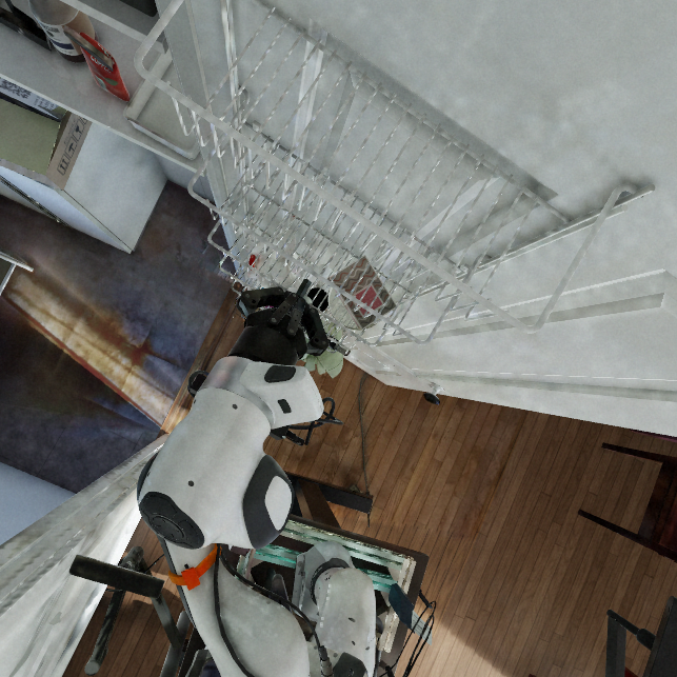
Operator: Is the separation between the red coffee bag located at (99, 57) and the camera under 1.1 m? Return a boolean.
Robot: True
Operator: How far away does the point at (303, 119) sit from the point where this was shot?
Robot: Approx. 0.47 m
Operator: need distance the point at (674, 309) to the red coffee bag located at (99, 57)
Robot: Approx. 0.92 m
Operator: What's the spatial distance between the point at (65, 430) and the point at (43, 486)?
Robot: Approx. 0.25 m
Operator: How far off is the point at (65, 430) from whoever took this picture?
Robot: Approx. 1.98 m
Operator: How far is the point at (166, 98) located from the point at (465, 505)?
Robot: Approx. 2.10 m
